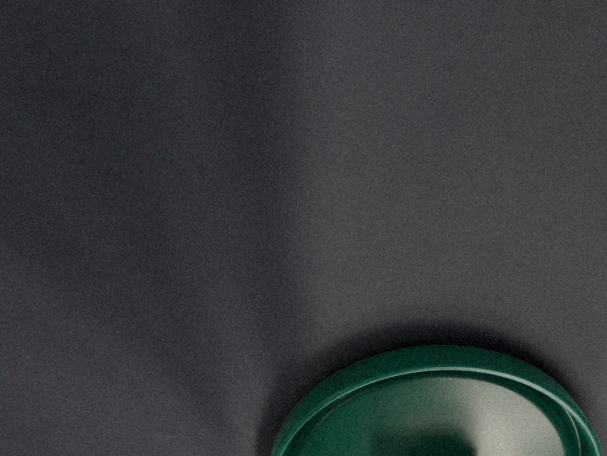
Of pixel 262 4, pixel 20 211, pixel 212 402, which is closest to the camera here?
pixel 262 4

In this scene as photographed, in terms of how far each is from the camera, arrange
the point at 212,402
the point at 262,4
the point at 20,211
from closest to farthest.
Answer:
the point at 262,4
the point at 20,211
the point at 212,402

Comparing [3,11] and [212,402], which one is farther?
[212,402]

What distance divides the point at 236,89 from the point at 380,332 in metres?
0.068

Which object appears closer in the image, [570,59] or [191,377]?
[570,59]

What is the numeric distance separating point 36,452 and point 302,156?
11.6 cm

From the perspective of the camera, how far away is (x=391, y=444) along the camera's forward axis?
0.505 ft

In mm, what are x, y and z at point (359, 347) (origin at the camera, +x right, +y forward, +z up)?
(14, 145, -30)

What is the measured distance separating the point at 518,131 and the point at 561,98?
1.0 cm

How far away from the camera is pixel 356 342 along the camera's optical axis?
14.4 cm

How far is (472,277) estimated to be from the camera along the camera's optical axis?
0.135 m

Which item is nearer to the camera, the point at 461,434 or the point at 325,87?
the point at 325,87

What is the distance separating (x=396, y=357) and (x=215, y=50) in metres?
0.083

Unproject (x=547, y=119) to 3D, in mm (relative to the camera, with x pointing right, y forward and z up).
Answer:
(51, 118, 23)

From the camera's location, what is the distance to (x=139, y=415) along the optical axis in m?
0.157

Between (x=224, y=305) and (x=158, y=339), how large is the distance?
0.066 feet

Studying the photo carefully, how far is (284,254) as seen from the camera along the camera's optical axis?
0.440 feet

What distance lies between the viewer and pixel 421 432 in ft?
0.498

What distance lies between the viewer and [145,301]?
0.141m

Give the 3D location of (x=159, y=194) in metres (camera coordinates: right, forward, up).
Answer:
(-0.032, 0.129, 0.008)

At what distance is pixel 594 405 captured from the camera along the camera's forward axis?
0.494 feet

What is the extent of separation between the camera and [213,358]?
14.8 centimetres

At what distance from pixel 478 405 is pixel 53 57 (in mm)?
128
